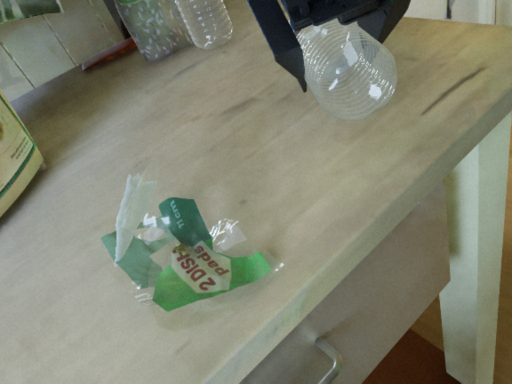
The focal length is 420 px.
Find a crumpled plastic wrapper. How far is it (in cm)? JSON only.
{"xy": [166, 252], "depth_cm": 25.4}
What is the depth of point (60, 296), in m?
0.30
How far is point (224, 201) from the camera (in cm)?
32.7
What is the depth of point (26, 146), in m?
0.43
